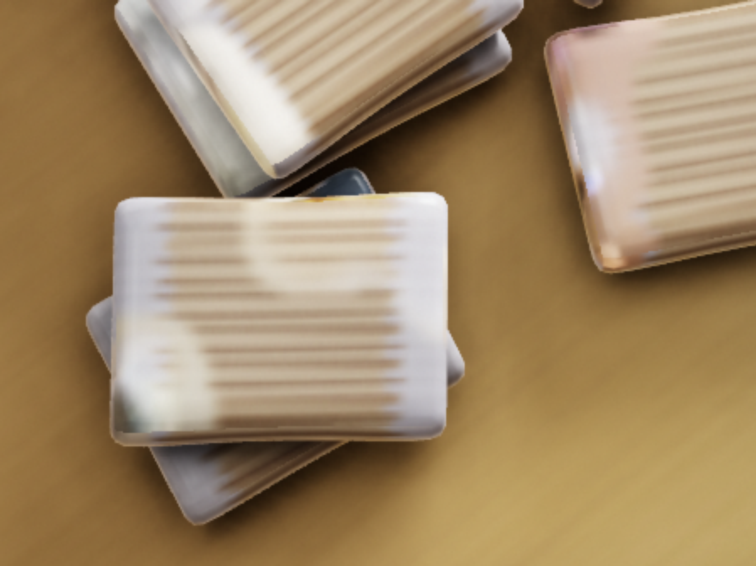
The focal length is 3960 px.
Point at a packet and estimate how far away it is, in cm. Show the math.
Location: (246, 336)
Endpoints: (112, 322), (447, 316)
Size in the image = √((447 - 112)² + (322 - 316)²) = 335 px
True size ≈ 7.2 cm
Distance = focal length · true size / size in the image = 3960 · 7.2 / 335 = 85.1 cm
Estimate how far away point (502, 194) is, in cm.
89.1
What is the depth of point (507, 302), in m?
0.887
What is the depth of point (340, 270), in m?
0.853
